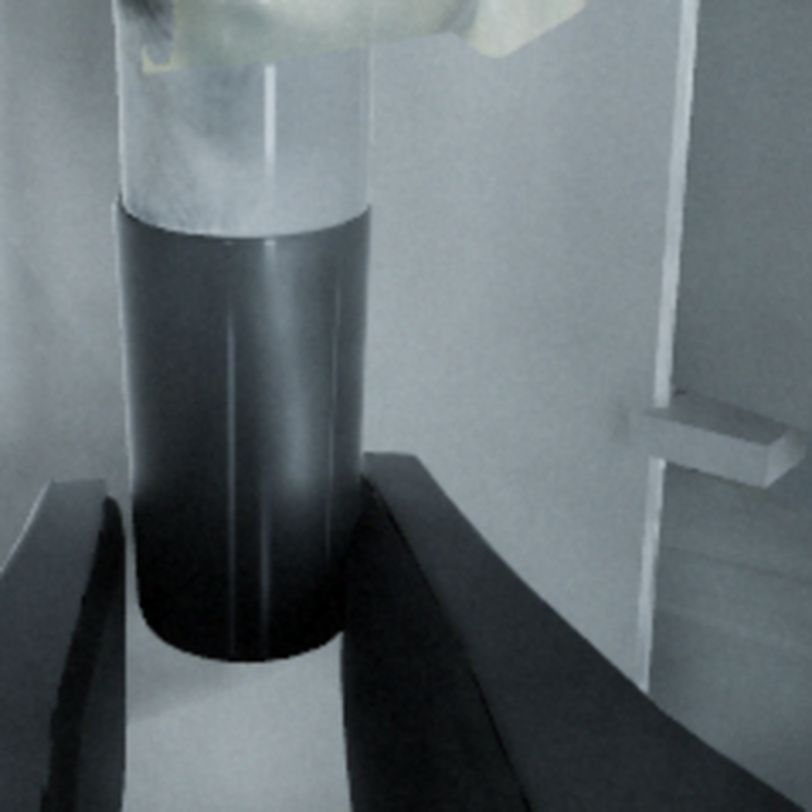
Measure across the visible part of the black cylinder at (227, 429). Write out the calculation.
Real size: about 1.5 cm
Endpoints: (126, 426), (363, 433)
Apparent size = sqrt((363 - 126)^2 + (433 - 426)^2) = 237 px
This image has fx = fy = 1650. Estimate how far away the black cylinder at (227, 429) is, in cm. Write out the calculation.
Depth = focal length * real size / apparent size = 1650 * 1.5 / 237 = 10.4 cm
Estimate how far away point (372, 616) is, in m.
0.10
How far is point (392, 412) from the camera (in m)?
0.15
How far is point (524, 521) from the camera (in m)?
0.14
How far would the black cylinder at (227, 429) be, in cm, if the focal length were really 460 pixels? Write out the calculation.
Depth = focal length * real size / apparent size = 460 * 1.5 / 237 = 2.9 cm
